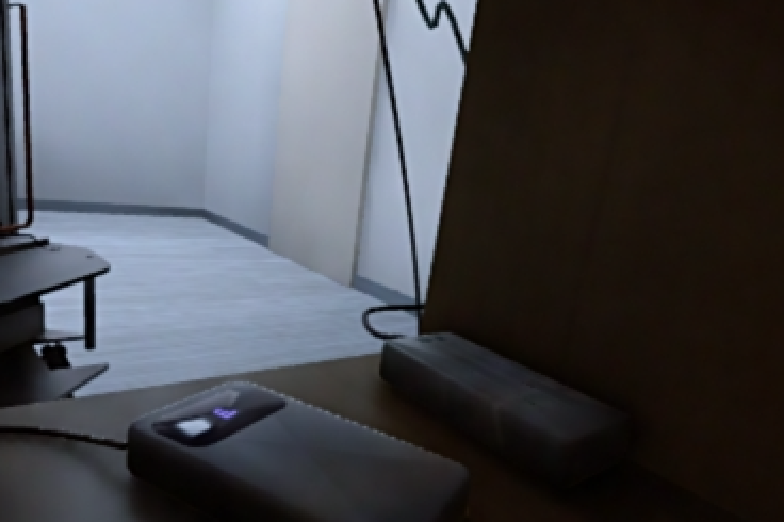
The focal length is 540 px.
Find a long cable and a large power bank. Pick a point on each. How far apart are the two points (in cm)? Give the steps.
Long cable: pixel (439, 7), depth: about 41.4 cm
Large power bank: pixel (446, 367), depth: about 32.0 cm
Offset in the image plane: about 26.6 cm
Depth offset = 41.4 - 32.0 = 9.4 cm
Distance = sqrt(offset in the image plane^2 + depth offset^2) = sqrt(26.6^2 + 9.4^2) = 28.2 cm
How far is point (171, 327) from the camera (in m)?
1.613
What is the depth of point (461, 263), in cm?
39.0
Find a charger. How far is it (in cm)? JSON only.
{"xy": [344, 499], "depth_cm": 19.2}
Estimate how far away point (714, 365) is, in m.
0.263
